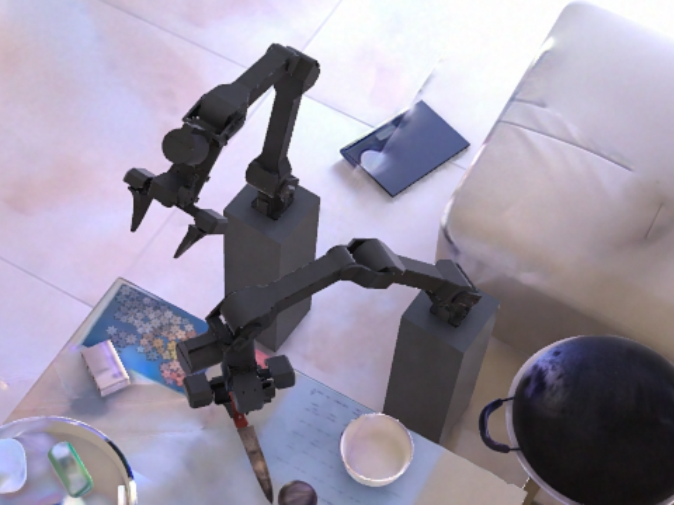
measured depth of the dark flat rectangular slab at (389, 150): 11.1 ft
depth reading for the black wok at (611, 431): 8.1 ft
the white round container at (384, 441) distance to camera: 8.0 ft
foreground pick, the pale blue rounded block at (6, 479) vs the point at (666, 345): the pale blue rounded block at (6, 479)
